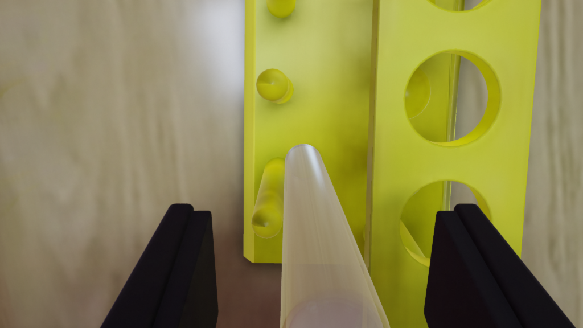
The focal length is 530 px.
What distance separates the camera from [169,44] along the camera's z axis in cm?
21.1

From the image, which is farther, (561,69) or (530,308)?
(561,69)

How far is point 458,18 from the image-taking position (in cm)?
12.5

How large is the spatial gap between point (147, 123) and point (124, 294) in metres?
0.156

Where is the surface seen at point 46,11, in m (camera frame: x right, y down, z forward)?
(-0.097, -0.060, 0.209)

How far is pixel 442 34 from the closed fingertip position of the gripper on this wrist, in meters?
0.065

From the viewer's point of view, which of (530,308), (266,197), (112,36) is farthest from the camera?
(112,36)

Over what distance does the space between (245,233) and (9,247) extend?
0.101 metres

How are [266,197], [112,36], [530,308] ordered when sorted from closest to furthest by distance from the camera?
1. [530,308]
2. [266,197]
3. [112,36]

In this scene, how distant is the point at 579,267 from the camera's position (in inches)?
8.85

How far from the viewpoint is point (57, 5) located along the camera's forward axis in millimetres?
209

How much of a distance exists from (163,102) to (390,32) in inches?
4.61

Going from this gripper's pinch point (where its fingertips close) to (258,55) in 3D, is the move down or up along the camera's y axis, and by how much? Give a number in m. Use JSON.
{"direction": "up", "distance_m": 0.059}

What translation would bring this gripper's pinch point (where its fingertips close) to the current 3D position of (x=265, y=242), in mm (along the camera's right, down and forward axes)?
(-16, 14, 118)

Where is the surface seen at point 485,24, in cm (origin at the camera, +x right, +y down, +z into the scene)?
(4.6, -3.3, 12.5)

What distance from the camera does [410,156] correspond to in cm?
13.0

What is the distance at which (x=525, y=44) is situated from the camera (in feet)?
0.413

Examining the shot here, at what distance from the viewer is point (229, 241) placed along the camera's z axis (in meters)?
0.224

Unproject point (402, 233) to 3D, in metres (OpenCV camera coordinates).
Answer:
(0.039, 0.024, 0.184)

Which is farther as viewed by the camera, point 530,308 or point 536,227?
point 536,227

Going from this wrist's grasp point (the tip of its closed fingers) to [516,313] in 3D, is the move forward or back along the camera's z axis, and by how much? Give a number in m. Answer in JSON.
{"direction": "back", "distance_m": 0.030}

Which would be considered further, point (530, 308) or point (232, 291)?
point (232, 291)

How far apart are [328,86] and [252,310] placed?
0.101m

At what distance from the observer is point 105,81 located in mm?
214

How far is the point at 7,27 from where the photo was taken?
210 millimetres

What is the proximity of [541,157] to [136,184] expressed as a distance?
16.8 centimetres
